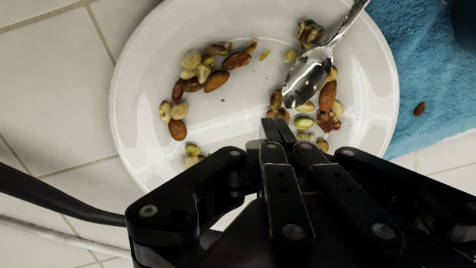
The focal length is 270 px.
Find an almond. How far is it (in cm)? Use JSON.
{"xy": [236, 60], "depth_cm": 18.7}
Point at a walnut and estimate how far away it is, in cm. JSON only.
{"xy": [308, 39], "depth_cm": 17.9}
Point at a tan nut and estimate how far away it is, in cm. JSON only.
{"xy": [174, 110], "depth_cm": 20.0}
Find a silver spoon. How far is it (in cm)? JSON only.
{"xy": [309, 67], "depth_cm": 19.4}
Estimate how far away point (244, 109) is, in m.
0.211
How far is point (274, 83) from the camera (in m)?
0.204
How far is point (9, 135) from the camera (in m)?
0.213
